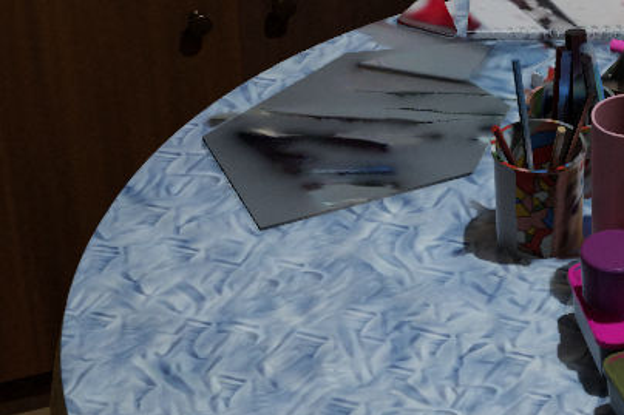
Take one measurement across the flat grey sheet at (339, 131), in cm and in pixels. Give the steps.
Physical size ≈ 31.0 cm
Edges: (217, 164), (490, 92)
Size in the image = √((490 - 217)² + (164 - 92)²) = 282 px
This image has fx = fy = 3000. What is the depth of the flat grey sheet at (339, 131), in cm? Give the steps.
Distance = focal length · physical size / size in the image = 3000 · 31.0 / 282 = 329.8 cm
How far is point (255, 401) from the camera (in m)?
2.819
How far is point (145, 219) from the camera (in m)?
3.064
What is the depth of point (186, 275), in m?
2.984
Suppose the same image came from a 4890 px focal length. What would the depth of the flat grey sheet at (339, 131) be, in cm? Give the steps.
Distance = focal length · physical size / size in the image = 4890 · 31.0 / 282 = 537.6 cm
